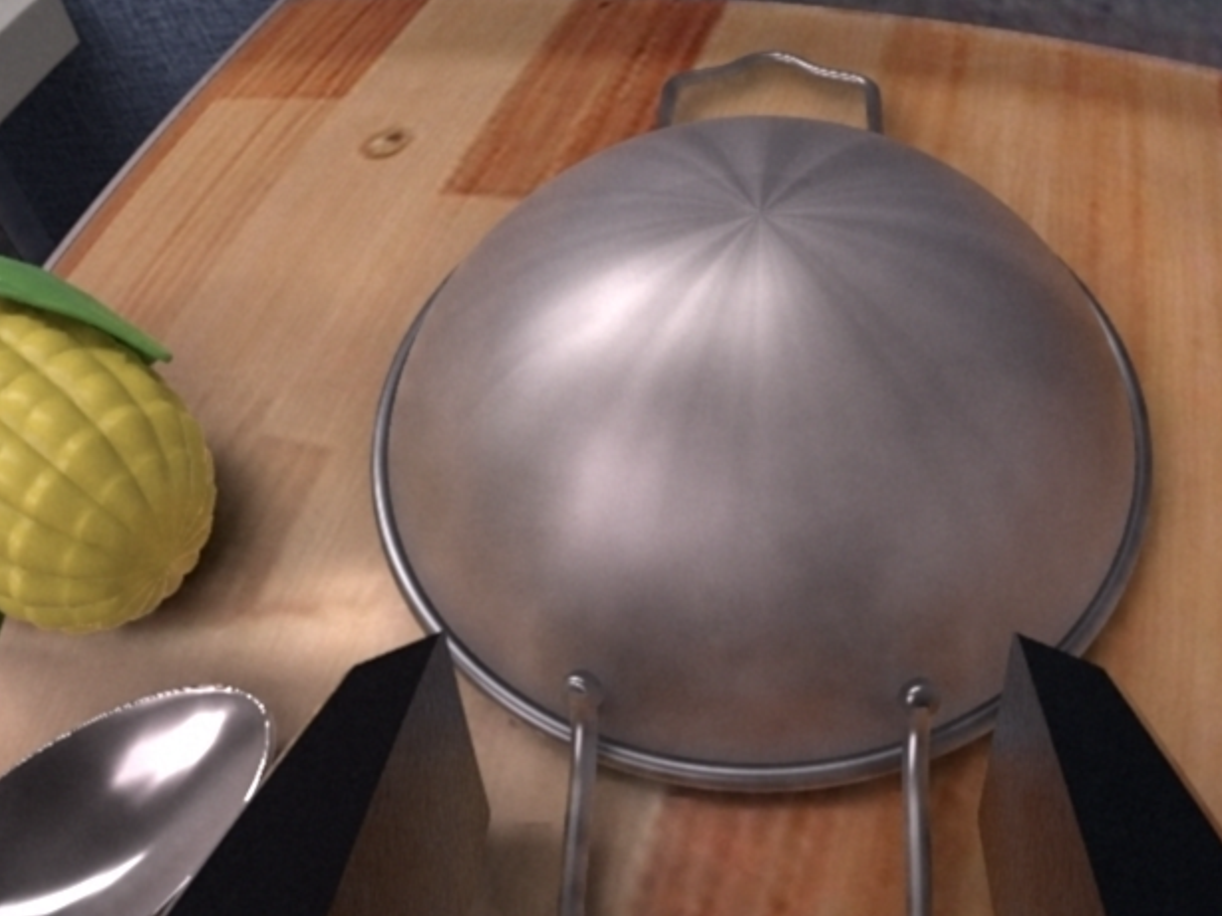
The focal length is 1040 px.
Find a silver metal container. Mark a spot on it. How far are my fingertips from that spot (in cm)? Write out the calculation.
Where the fingertips would meet: at (728, 755), depth ≈ 9.1 cm
Silver metal container: at (879, 473), depth ≈ 9.8 cm
Forward = object depth - fingertip depth = 9.8 - 9.1 = 0.7 cm
Right of the fingertips ≈ 1.4 cm
Down from the fingertips ≈ -2.5 cm
Distance = √(forward² + right² + down²) = √(0.7² + 1.4² + (-2.5)²) = 2.9 cm
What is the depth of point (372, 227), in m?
0.154
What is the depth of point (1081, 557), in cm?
11.0
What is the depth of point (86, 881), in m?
0.094
